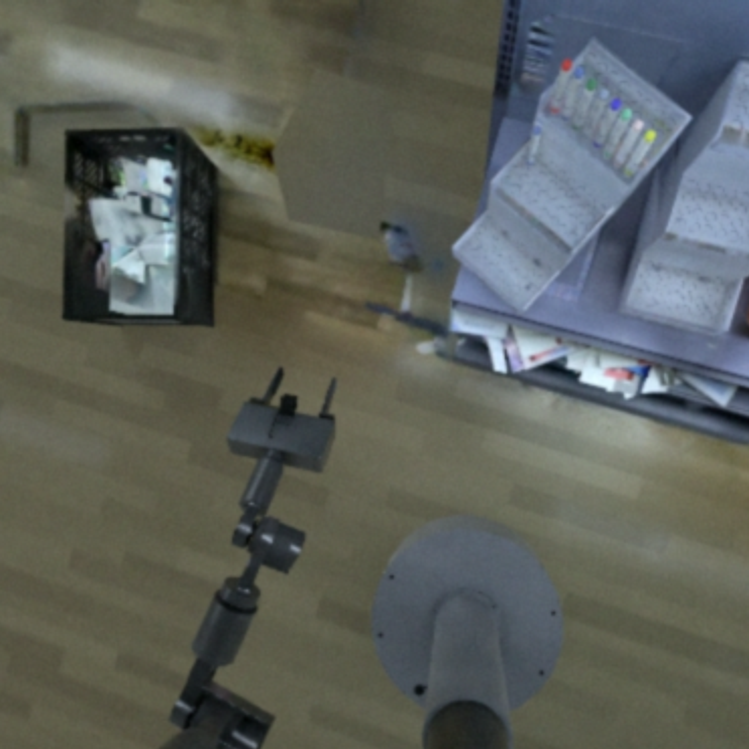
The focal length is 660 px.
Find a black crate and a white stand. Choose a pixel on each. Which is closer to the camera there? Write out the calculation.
Black crate: at (89, 174), depth ≈ 196.0 cm
White stand: at (731, 212), depth ≈ 85.2 cm
Depths: 85.2 < 196.0
Closer to the camera: white stand
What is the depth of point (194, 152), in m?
1.94
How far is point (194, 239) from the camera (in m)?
1.95
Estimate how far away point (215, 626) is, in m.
1.00
